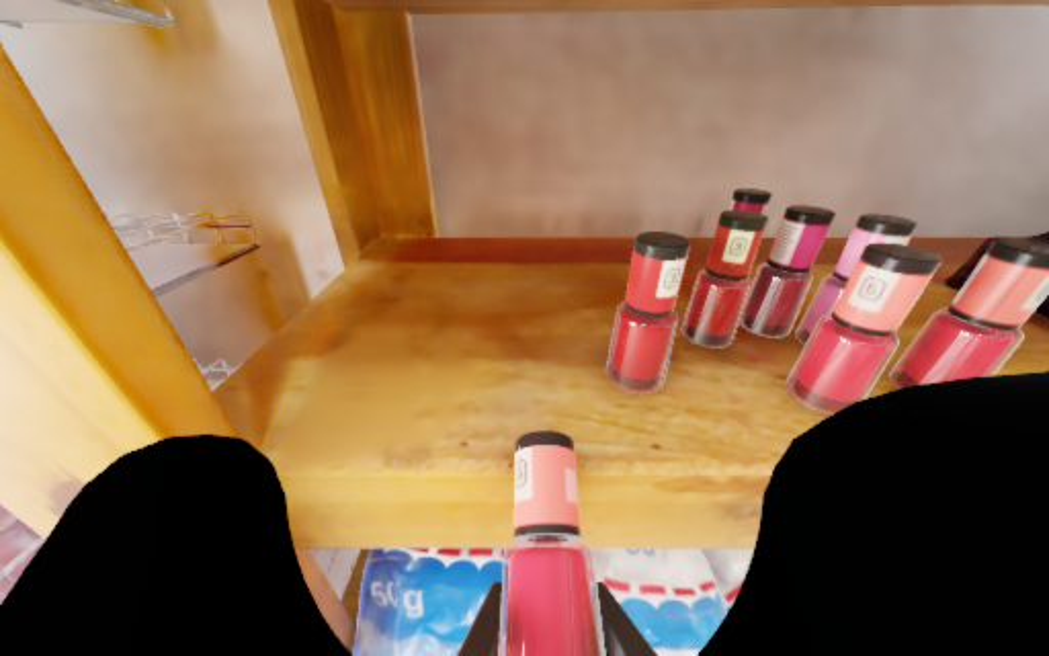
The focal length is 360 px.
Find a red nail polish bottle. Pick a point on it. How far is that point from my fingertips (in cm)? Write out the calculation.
Where the fingertips would meet: pixel (547, 597), depth ≈ 11.4 cm
Red nail polish bottle: pixel (654, 343), depth ≈ 16.1 cm
Forward = object depth - fingertip depth = 16.1 - 11.4 = 4.7 cm
Right of the fingertips ≈ 5.1 cm
Down from the fingertips ≈ -7.9 cm
Total distance = √(forward² + right² + down²) = √(4.7² + 5.1² + (-7.9)²) = 10.5 cm
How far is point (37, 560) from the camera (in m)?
0.010
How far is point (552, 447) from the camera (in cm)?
12.2
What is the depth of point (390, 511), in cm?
15.0
